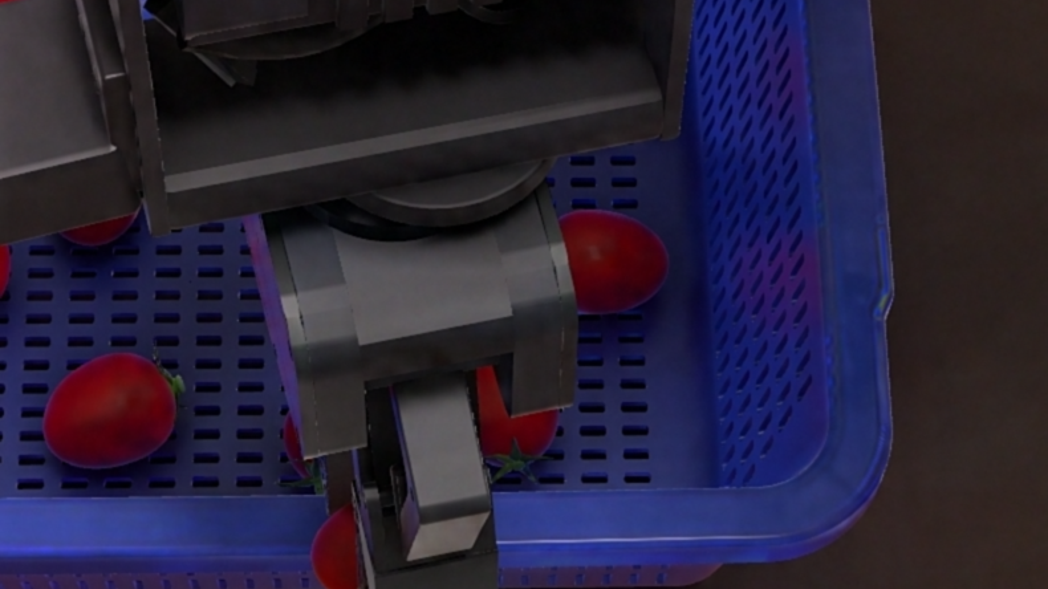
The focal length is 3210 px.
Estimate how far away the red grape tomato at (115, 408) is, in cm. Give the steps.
Actual size ~ 4.0 cm
Opposite edges: (43, 433), (184, 386)
Apparent size = sqrt((184 - 43)**2 + (433 - 386)**2) = 149 px
Distance = focal length * actual size / apparent size = 3210 * 4.0 / 149 = 86.2 cm
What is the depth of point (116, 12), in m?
0.523
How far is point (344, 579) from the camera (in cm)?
73.2
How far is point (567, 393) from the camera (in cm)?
61.8
